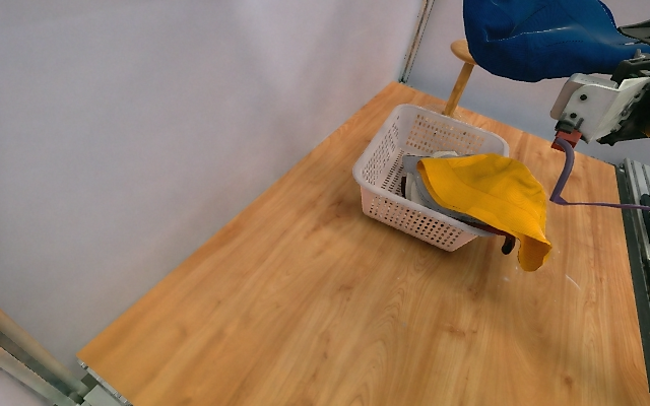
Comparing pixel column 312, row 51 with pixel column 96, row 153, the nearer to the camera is pixel column 96, row 153.
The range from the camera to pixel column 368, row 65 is 879 mm.
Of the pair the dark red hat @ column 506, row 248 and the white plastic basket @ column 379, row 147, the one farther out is the white plastic basket.
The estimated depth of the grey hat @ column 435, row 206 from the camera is 608 mm.
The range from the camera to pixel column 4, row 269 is 301 mm.
